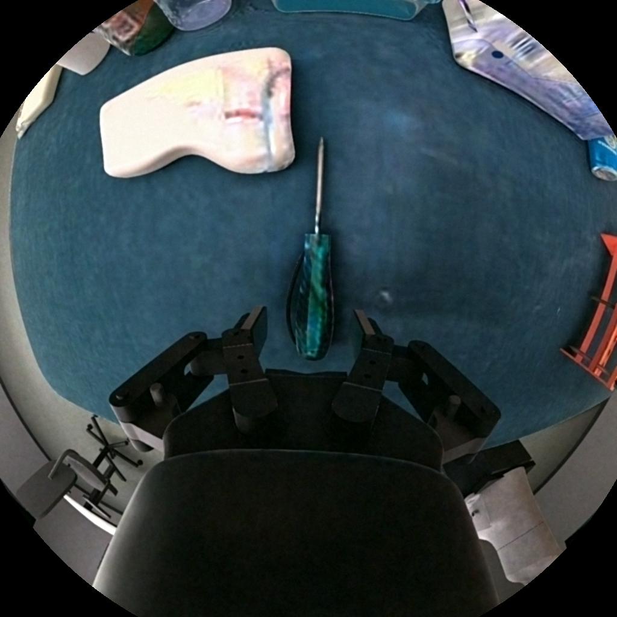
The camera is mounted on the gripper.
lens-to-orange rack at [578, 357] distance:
171 mm
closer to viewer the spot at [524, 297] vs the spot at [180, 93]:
the spot at [180, 93]
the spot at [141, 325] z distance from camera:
193 mm
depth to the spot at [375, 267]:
172 mm
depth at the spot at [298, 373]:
88 mm
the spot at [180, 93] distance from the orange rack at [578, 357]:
493 mm
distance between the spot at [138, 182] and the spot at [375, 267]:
207 mm
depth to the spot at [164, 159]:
130 mm
